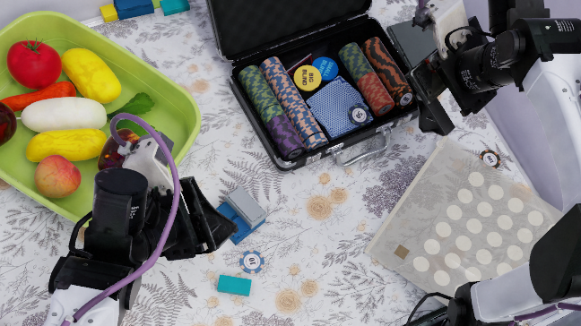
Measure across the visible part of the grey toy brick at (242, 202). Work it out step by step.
Real size: about 6.6 cm
Opposite edges: (231, 191), (260, 222)
Size in pixels = sqrt((260 - 231)^2 + (222 - 191)^2) = 42 px
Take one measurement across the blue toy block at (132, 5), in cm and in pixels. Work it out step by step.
Real size: about 6.5 cm
Opposite edges: (115, 9), (152, 1)
Size in pixels = sqrt((152 - 115)^2 + (9 - 1)^2) = 38 px
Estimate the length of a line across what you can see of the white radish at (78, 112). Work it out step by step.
Real size: about 20.1 cm
Opposite edges: (20, 116), (150, 108)
Size in pixels = sqrt((150 - 20)^2 + (116 - 108)^2) = 130 px
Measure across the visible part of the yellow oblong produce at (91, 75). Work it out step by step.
Real size: about 11.0 cm
Opposite edges: (71, 49), (111, 102)
Size in pixels = sqrt((111 - 71)^2 + (102 - 49)^2) = 66 px
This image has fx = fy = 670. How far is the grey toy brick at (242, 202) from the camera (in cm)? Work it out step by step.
Distance from the camera = focal length * real size / size in pixels = 670 * 6.6 / 42 = 105.3 cm
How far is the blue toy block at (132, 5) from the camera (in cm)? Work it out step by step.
Distance from the camera = focal length * real size / size in pixels = 670 * 6.5 / 38 = 114.6 cm
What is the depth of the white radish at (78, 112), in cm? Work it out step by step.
Distance from the camera = focal length * real size / size in pixels = 670 * 20.1 / 130 = 103.6 cm
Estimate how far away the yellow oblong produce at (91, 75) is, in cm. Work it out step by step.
Distance from the camera = focal length * real size / size in pixels = 670 * 11.0 / 66 = 111.7 cm
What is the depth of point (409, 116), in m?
1.175
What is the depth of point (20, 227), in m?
1.040
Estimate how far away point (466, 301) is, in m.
0.941
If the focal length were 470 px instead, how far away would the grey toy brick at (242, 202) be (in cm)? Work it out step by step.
Distance from the camera = focal length * real size / size in pixels = 470 * 6.6 / 42 = 73.9 cm
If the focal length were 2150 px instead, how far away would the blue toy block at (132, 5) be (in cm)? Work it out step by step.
Distance from the camera = focal length * real size / size in pixels = 2150 * 6.5 / 38 = 367.8 cm
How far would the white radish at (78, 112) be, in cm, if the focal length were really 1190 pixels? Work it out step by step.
Distance from the camera = focal length * real size / size in pixels = 1190 * 20.1 / 130 = 184.0 cm
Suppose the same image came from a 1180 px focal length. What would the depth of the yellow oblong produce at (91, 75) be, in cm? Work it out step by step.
Distance from the camera = focal length * real size / size in pixels = 1180 * 11.0 / 66 = 196.7 cm
